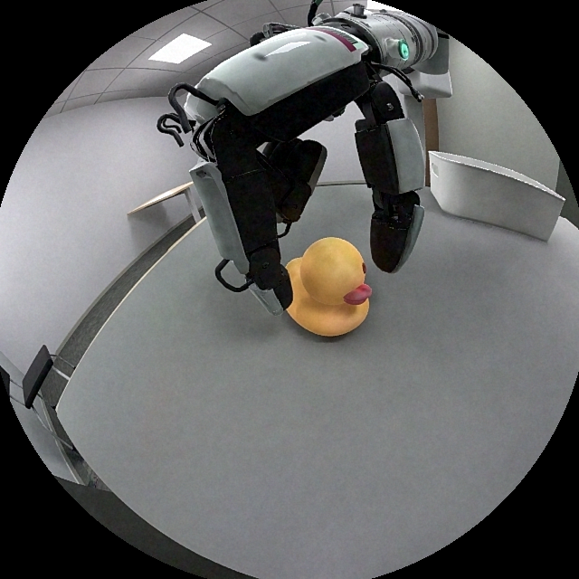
Estimate how far from the lens the white plastic basket at (x=509, y=209) is. In centimeters, please. Answer: That's 17.3 cm.
Depth reading at the yellow rubber duck at (x=317, y=284)? In centimeters, please. Answer: It's roughly 11.1 cm from the lens.
Is it more than 4.5 cm from the camera to pixel (x=140, y=420)? Write 1 for yes and 0 for no. Answer: 1
At what distance from the camera does pixel (x=363, y=340) appear? In centimeters, please. Answer: The camera is 13.3 cm from pixel (x=363, y=340).
